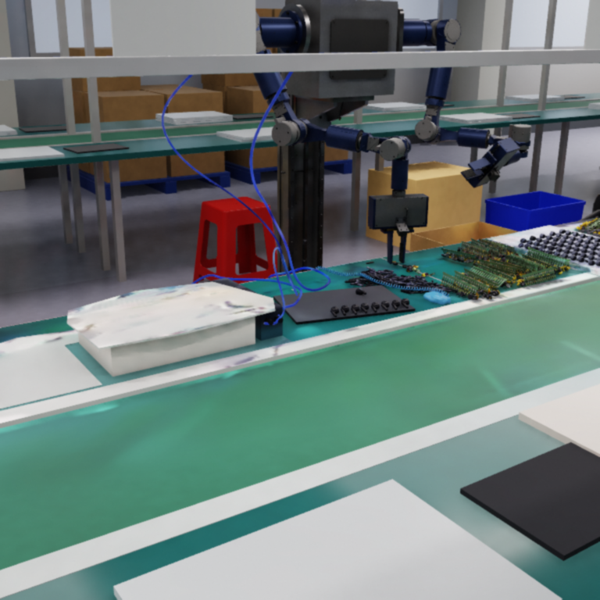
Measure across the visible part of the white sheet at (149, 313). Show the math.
Actual size ≈ 39.9 cm
Edge pixels: (73, 328), (259, 294)
Size in the image = √((259 − 73)² + (328 − 294)²) = 189 px
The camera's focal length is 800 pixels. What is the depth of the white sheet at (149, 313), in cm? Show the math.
Distance = focal length × actual size / size in the image = 800 × 39.9 / 189 = 168.9 cm
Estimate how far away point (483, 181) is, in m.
2.382
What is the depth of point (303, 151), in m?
2.615
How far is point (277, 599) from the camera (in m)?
0.903
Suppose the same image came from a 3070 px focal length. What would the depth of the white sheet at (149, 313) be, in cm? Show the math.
Distance = focal length × actual size / size in the image = 3070 × 39.9 / 189 = 648.1 cm
